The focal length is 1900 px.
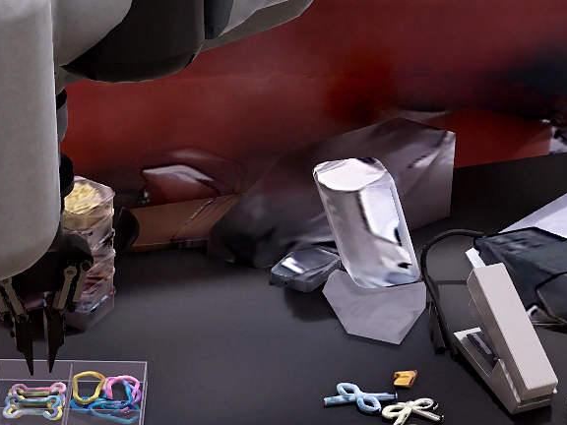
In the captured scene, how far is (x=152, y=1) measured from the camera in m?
1.16

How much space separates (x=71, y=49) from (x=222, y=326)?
2.289 feet

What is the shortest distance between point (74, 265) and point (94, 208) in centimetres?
23.6

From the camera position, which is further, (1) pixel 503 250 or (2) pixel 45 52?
(1) pixel 503 250

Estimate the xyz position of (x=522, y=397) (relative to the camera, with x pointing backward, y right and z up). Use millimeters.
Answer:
(-1701, 213, -166)

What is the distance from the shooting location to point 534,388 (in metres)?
1.69

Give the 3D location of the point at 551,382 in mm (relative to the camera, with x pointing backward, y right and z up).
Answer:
(-1695, 239, -151)

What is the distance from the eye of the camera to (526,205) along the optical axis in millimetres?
2027

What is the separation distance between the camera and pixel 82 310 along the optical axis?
1806 millimetres

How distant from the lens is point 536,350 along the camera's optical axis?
1.71m

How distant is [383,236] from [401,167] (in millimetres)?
133

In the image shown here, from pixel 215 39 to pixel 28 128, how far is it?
0.33 metres

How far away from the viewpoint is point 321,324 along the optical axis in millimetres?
1834

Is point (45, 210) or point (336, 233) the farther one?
point (336, 233)

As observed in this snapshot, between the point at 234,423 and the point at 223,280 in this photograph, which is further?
the point at 223,280

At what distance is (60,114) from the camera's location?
1441 millimetres

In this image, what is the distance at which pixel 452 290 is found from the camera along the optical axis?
188.7 cm
